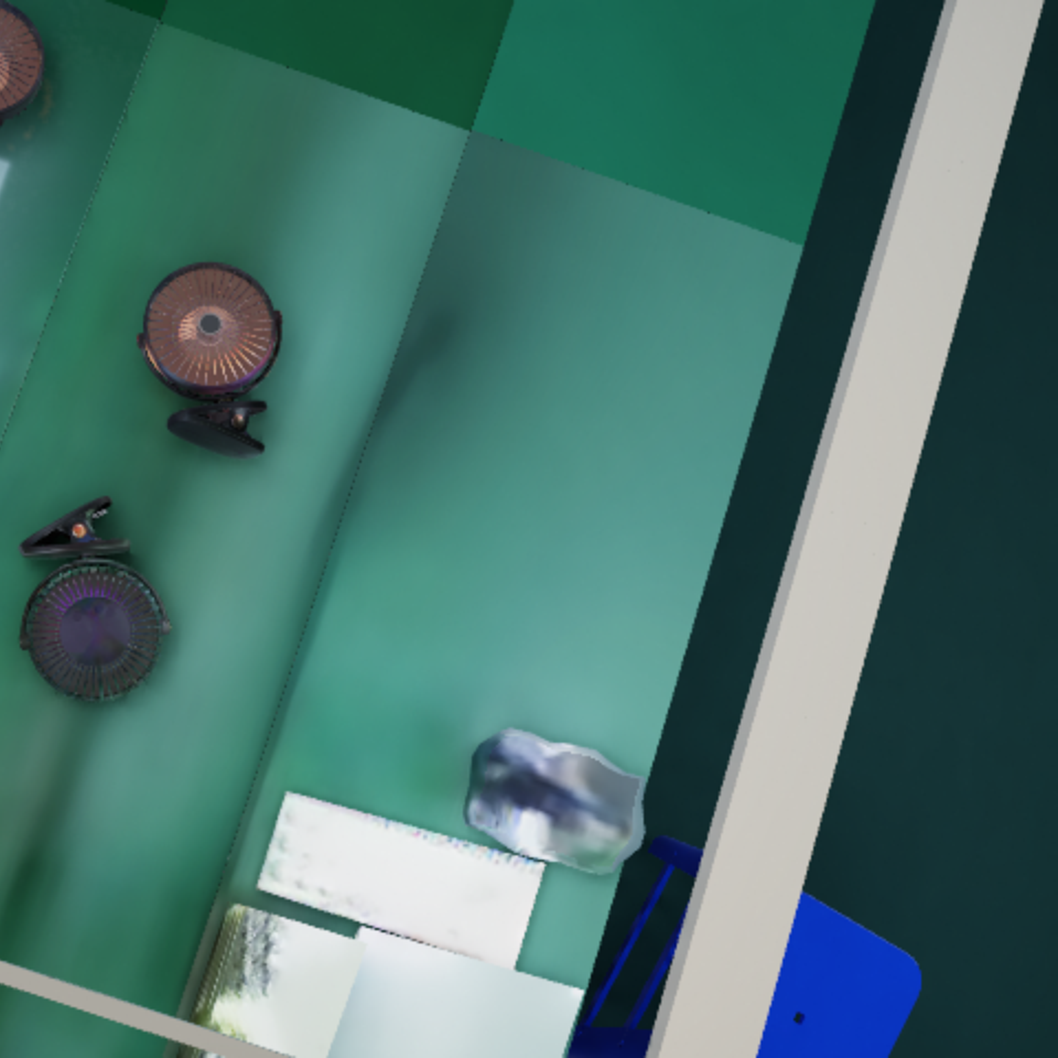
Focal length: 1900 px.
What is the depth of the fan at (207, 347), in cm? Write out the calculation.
True span ≈ 20.8 cm
Edges: (192, 442), (221, 262)
Apparent span = √((221 - 192)² + (442 - 262)²) = 182 px
Depth = focal length · true span / apparent span = 1900 · 20.8 / 182 = 217.1 cm
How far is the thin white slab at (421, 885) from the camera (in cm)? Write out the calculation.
True span ≈ 29.2 cm
Edges: (271, 843), (528, 916)
Apparent span = √((528 - 271)² + (916 - 843)²) = 267 px
Depth = focal length · true span / apparent span = 1900 · 29.2 / 267 = 207.8 cm
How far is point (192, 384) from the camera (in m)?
2.094
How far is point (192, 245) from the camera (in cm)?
219.0
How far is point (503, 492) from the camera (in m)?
2.170
